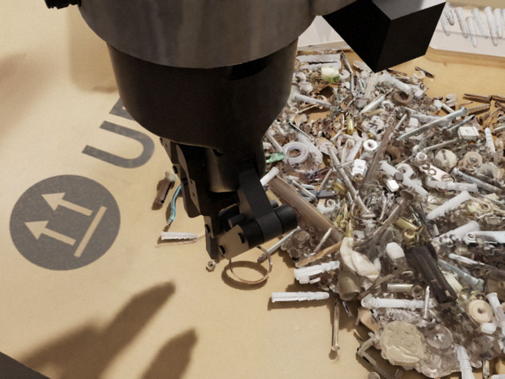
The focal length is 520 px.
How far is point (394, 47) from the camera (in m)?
0.196
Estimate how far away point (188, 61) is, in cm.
16.0
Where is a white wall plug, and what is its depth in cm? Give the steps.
Pixel: (287, 294)
Endpoints: (271, 296), (328, 296)
Apparent span = 328 - 271 = 57 px
Physical span ~ 3.9 cm
Distance = focal length * physical span / apparent span = 520 * 3.9 / 57 = 35.6 cm
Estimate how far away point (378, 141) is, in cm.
42.6
